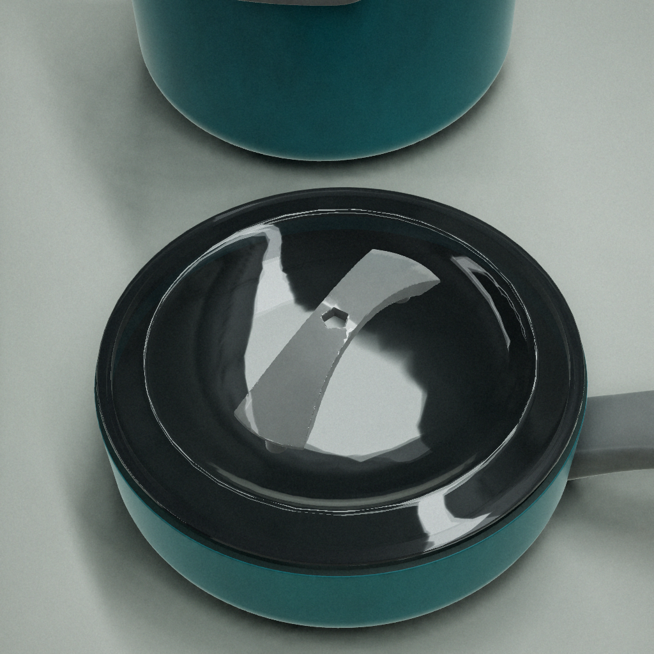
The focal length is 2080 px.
> Does the cookware at column 405, row 439 appear closer to the camera than the spot at column 163, row 93 in this picture?
[1] Yes [2] No
[1] Yes
> What distance separates the spot at column 346, row 110 from the camera?
[1] 8.8 in [2] 21.3 in [3] 13.7 in
[2] 21.3 in
> From where the camera stands, is the spot at column 588, row 131 or the spot at column 526, row 556 closer?
[1] the spot at column 588, row 131 [2] the spot at column 526, row 556
[2] the spot at column 526, row 556
> Is the spot at column 70, row 237 less than 50 in away from where the picture was taken?
[1] Yes [2] No
[1] Yes
